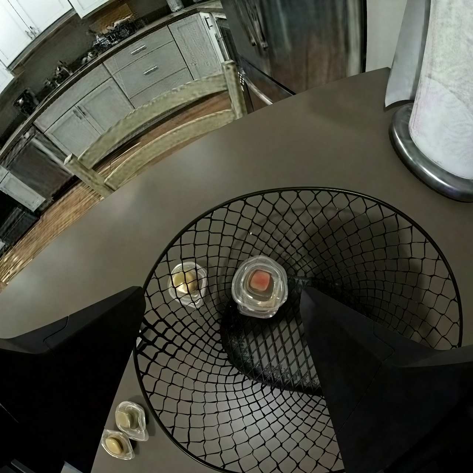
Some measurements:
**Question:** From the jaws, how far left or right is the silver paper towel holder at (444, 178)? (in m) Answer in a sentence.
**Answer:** For the fingers to line up with the silver paper towel holder at (444, 178), the hand should shift 0.252m to the right.

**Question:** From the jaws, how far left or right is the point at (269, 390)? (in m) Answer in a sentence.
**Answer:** For the fingers to line up with the point at (269, 390), the hand should shift 0.037m to the right.

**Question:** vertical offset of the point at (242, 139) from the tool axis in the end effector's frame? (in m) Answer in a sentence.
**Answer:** The TCP, moving up or down in gripper coordinates to center on the point at (242, 139), needs to go 0.090m up.

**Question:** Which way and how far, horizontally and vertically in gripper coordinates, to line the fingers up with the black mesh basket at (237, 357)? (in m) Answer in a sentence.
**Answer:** The alignment correction needed for the black mesh basket at (237, 357) in the gripper's frame is 0.007m to the right and 0.121m down.

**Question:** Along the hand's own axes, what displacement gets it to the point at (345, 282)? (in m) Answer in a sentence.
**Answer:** The fingertips will meet the point at (345, 282) after a gripper-frame move of 0.113m to the right, 0.055m down and 0.106m forward.

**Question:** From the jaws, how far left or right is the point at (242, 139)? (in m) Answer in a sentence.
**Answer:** For the fingers to line up with the point at (242, 139), the hand should shift 0.015m to the right.

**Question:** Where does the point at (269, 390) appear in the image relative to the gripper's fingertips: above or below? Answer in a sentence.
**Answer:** In the image, the point at (269, 390) is below the gripper's fingertips.

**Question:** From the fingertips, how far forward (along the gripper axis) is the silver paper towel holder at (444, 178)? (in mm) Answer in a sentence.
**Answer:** The gripper's remaining advance to be level with the silver paper towel holder at (444, 178) is 124mm.

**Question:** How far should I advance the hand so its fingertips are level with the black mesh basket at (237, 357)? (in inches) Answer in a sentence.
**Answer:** The along-axis distance from the fingertips to the black mesh basket at (237, 357) works out to 3.1in.

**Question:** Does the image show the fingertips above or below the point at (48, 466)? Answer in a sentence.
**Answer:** In the image, the fingertips are above the point at (48, 466).

